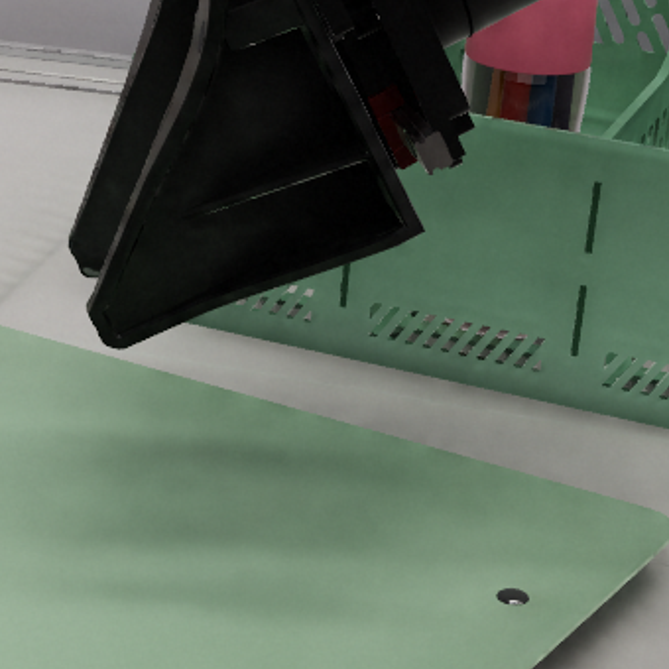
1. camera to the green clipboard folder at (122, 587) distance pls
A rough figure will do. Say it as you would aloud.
fifty-five centimetres
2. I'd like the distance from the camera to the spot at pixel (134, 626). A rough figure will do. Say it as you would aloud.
fifty-three centimetres
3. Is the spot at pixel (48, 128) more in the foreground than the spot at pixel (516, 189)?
no
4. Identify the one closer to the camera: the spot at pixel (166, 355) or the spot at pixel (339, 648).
the spot at pixel (339, 648)
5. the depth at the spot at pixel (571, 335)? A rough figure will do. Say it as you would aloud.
seventy centimetres
